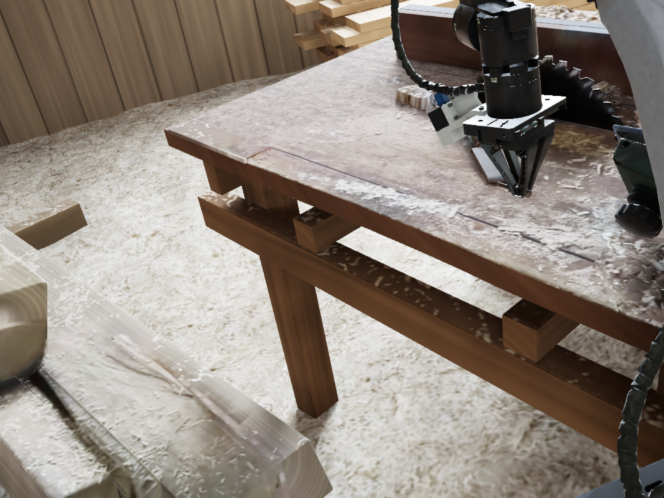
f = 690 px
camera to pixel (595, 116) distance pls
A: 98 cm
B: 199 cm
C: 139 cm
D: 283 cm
A: 98 cm
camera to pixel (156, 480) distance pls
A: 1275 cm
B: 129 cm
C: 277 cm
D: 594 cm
B: 129 cm
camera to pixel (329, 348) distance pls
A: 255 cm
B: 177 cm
B: 177 cm
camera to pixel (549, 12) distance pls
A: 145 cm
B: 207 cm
A: 145 cm
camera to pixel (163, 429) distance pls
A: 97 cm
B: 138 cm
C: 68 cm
B: 138 cm
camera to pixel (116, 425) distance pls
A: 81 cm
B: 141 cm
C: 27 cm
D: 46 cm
B: 141 cm
